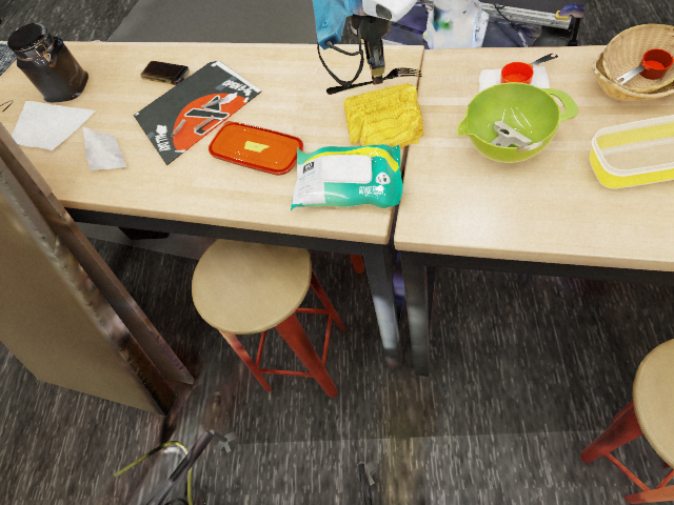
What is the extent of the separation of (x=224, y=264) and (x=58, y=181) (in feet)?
1.533

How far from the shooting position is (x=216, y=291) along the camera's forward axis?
1353mm

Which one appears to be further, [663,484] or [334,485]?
[334,485]

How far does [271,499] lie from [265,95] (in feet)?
4.360

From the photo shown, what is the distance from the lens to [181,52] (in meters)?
1.465

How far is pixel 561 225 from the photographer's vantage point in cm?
98.2

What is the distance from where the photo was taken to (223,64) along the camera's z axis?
1.396 m

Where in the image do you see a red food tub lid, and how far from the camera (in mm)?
(282, 149), 1188 mm

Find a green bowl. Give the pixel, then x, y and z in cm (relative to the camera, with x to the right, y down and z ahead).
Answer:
(493, 102), at (34.8, -33.4, 111.0)

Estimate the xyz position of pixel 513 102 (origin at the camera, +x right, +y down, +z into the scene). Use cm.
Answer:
(39.1, -33.3, 110.7)

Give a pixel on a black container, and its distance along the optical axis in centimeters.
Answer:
(30,44), 129.2 centimeters

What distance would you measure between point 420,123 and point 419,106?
7.9 cm

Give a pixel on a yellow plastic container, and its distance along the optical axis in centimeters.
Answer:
(651, 142), 103.8 centimeters

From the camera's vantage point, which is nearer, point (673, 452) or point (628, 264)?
point (628, 264)

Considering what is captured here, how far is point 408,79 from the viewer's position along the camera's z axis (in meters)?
1.262

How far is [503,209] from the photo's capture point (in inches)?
40.24

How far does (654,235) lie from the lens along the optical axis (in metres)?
0.939

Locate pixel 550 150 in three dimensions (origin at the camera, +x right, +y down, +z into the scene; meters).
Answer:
(0.460, -0.219, 1.077)

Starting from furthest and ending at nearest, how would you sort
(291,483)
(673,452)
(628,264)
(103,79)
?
(291,483) > (103,79) > (673,452) > (628,264)

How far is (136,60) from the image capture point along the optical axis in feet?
4.851

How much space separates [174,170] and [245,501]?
1.179 metres

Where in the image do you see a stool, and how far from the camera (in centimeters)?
(283, 277), 134.1 centimeters
